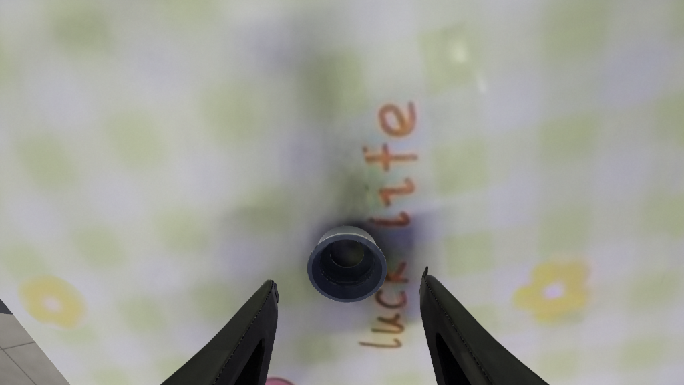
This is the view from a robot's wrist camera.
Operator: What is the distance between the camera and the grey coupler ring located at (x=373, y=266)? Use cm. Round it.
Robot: 12
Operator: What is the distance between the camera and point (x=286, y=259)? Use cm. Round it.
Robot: 13
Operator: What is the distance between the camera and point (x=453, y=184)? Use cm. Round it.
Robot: 11
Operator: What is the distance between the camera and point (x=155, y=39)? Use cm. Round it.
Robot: 10
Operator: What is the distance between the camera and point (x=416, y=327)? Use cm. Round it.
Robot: 14
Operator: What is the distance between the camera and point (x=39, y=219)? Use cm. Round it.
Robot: 12
